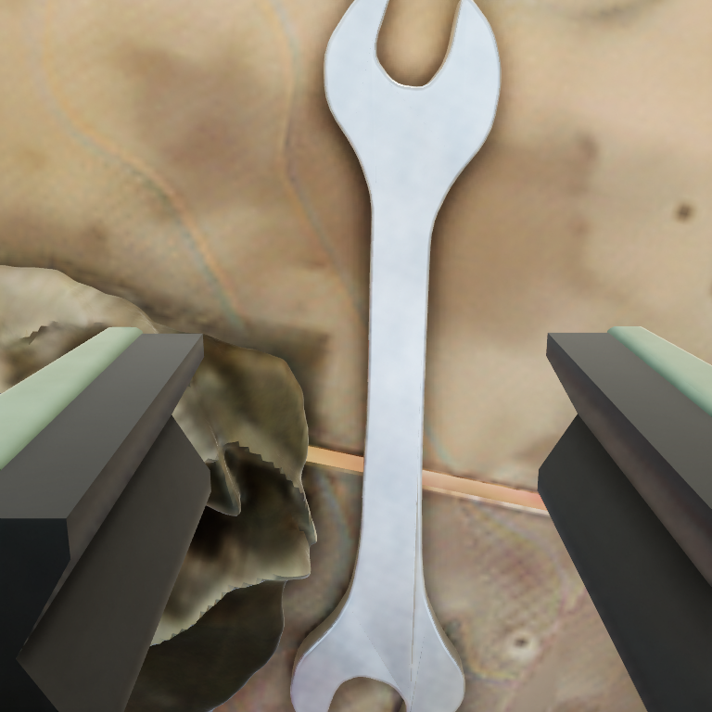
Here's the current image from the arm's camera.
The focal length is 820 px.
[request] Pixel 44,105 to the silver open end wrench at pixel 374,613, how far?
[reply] 0.118 metres
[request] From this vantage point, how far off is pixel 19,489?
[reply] 0.057 metres
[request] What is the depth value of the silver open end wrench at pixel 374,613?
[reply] 0.170 metres
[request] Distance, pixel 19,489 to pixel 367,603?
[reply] 0.123 metres
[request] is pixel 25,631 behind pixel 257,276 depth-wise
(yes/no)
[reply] No
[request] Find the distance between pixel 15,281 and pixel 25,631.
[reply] 0.108 metres
